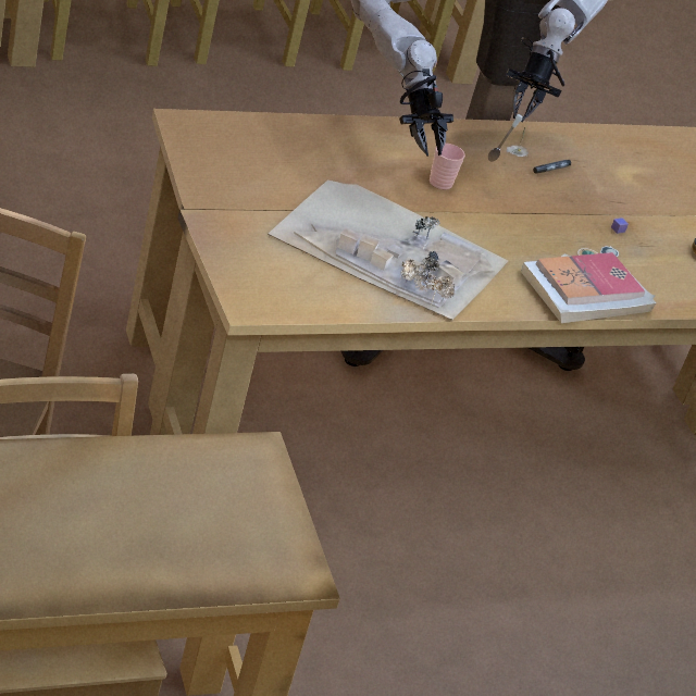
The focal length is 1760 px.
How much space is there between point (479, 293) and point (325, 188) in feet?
1.69

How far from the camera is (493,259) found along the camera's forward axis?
4.49m

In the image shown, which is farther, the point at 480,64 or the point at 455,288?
the point at 480,64

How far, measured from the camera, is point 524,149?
490.9 centimetres

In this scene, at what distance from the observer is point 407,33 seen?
180.21 inches

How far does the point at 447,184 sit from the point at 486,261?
1.050 ft

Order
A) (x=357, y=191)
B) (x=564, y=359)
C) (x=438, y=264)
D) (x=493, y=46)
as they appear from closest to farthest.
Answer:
(x=438, y=264) < (x=357, y=191) < (x=493, y=46) < (x=564, y=359)

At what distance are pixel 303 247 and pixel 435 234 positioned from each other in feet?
1.24

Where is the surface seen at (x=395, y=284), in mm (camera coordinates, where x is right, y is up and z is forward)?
(115, 155, 4287)

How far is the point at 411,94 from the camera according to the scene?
4515mm

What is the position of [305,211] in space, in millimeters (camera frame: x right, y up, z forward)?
(-109, 345, 4463)

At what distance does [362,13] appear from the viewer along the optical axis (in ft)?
15.38

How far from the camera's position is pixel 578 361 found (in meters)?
5.42

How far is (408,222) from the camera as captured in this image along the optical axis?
14.866 feet

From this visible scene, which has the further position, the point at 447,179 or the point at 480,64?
the point at 480,64

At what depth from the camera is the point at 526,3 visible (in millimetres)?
4814

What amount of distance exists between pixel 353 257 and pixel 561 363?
127.8 cm
